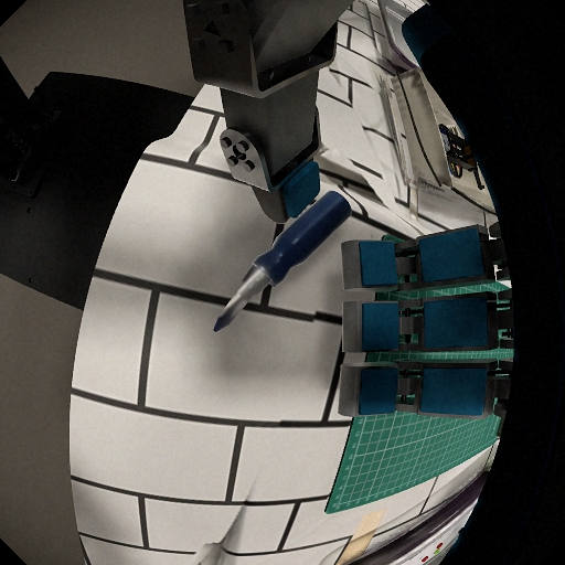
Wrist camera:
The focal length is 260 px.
Input: Find the distance between the spot at pixel <162, 112> and the camera.
Output: It's 45.1 centimetres away.
Input: which is nearer, the spot at pixel <445, 514> or the blue screwdriver near <318, 231>
Output: It's the blue screwdriver near <318, 231>.
Input: Which has the larger depth value, the spot at pixel <305, 91> or the spot at pixel <297, 258>?
Output: Looks like the spot at pixel <297, 258>.
Input: Tell me if the spot at pixel <295, 233> is beyond 7.1 centimetres from the camera. (Y/N)
Output: Y
Input: Need depth of the spot at pixel <382, 348> from the camera.
Output: It's 11.3 centimetres away.
Input: does the spot at pixel <457, 160> sit further than 9.5 centimetres away from the lens
(Y/N)
Output: Y
Input: In three-dimensional space, how far apart are the spot at pixel <305, 91> and the spot at pixel <162, 112>?
Output: Approximately 56.5 centimetres.
